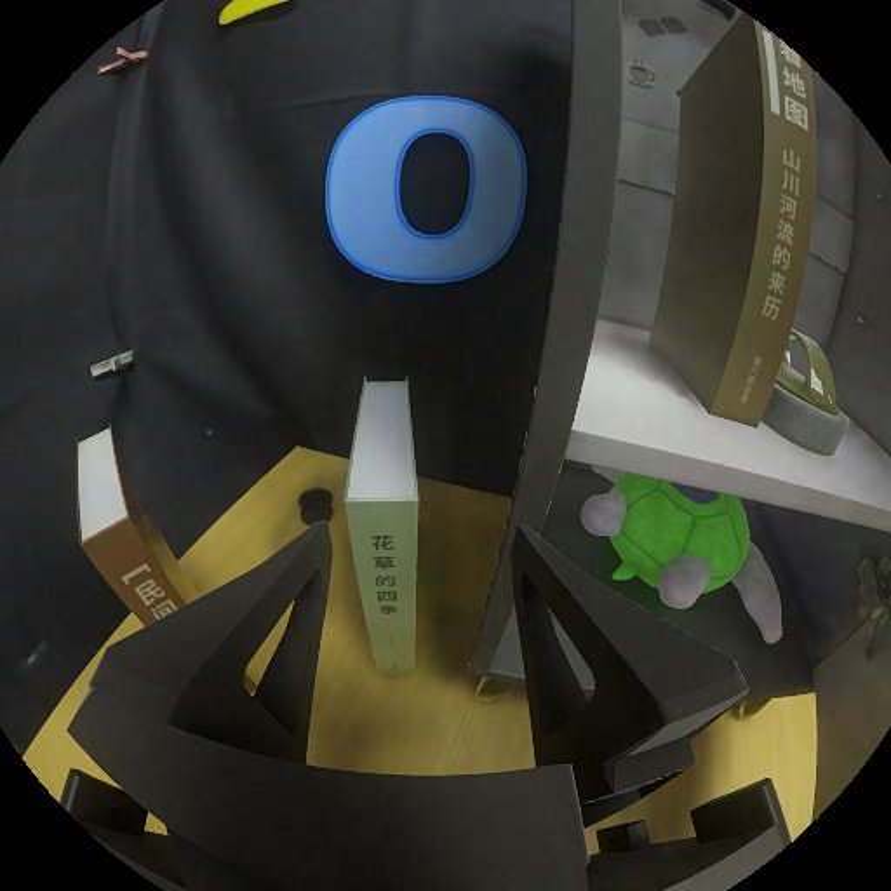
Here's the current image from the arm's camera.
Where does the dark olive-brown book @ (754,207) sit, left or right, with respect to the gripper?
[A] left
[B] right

B

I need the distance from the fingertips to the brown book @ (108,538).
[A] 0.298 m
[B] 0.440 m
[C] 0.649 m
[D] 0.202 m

D

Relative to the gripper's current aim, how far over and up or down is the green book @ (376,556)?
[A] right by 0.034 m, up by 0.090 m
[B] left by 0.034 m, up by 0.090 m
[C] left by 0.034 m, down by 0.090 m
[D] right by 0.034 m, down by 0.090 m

C

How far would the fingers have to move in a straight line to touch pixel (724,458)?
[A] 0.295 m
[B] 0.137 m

B

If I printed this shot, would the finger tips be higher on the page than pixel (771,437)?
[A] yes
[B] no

B

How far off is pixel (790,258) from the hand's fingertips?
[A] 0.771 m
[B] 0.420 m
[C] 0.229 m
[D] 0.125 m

C

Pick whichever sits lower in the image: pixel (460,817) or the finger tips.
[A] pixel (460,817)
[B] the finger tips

A

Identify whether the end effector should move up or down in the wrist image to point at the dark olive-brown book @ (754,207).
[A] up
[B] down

A

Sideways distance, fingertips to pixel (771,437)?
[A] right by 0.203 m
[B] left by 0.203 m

A

